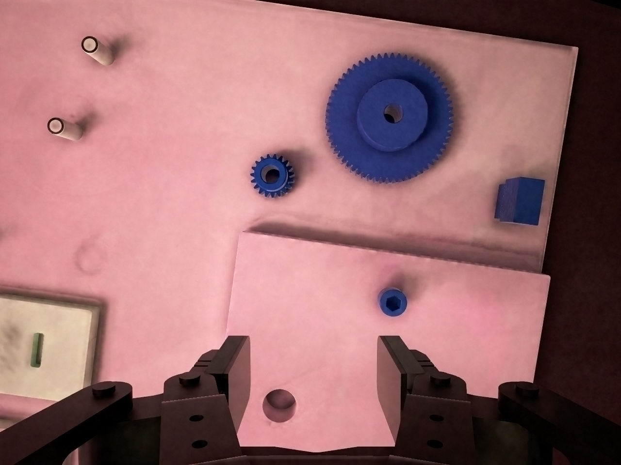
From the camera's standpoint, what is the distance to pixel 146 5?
0.221 metres

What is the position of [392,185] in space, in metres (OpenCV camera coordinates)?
(0.041, -0.024, 0.225)

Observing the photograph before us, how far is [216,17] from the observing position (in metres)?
0.221

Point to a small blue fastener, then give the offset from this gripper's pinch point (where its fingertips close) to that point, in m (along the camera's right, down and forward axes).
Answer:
(392, 302), offset (0.036, -0.013, 0.056)

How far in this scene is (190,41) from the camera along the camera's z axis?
22.2cm

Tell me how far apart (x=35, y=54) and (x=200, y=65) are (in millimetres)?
81

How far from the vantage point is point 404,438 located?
2.86 inches

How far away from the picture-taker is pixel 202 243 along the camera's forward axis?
8.89 inches

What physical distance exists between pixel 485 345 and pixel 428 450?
0.160 metres

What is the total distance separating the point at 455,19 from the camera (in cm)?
22.8

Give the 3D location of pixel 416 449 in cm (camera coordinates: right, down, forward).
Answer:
(1.6, 3.4, 6.9)

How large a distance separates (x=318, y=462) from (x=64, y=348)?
18.9 centimetres

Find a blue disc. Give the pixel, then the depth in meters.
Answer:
[358,127], 0.212 meters

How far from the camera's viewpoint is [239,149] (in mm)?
224

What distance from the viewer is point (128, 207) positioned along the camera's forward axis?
0.739 feet

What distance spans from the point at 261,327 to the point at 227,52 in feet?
0.446
